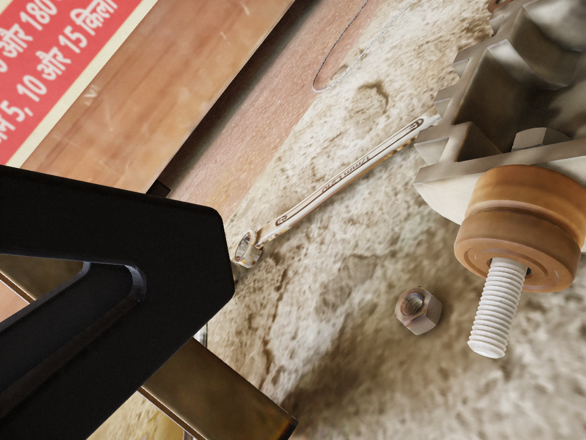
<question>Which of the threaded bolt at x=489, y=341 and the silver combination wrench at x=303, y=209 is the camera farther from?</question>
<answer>silver combination wrench</answer>
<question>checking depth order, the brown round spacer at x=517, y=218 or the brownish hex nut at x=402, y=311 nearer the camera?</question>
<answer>brown round spacer</answer>
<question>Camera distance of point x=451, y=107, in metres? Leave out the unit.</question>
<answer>0.20</answer>
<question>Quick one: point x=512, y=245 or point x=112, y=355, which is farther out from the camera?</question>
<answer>point x=512, y=245</answer>
